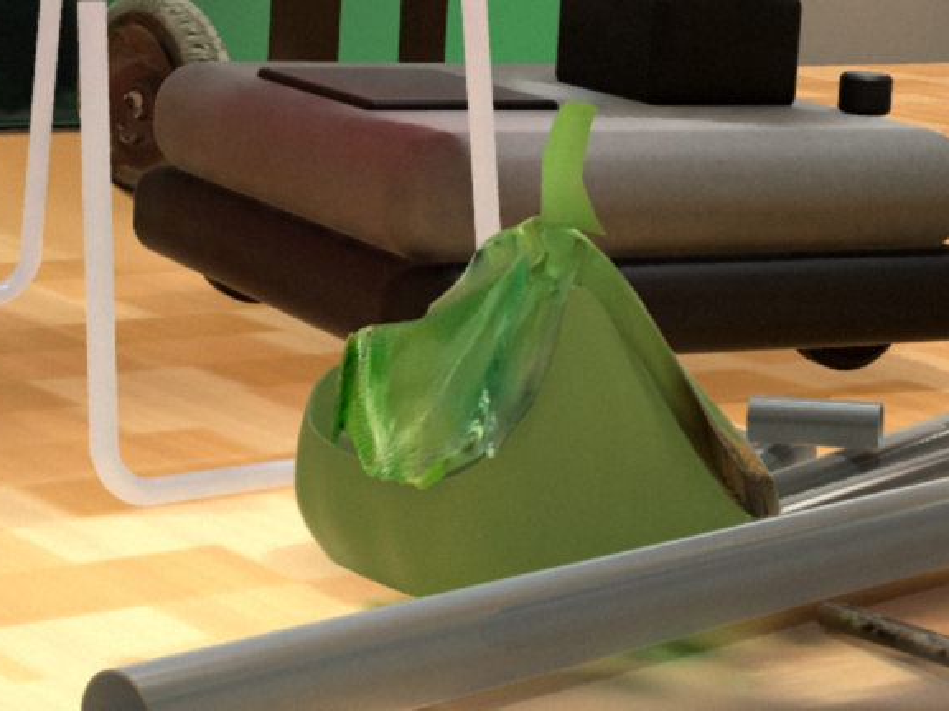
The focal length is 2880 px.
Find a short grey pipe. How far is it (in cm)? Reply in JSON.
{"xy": [804, 430], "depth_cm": 172.7}
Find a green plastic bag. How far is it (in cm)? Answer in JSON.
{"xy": [537, 293], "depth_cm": 147.8}
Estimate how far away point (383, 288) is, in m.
1.878
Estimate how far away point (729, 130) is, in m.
2.008
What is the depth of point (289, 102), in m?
2.052
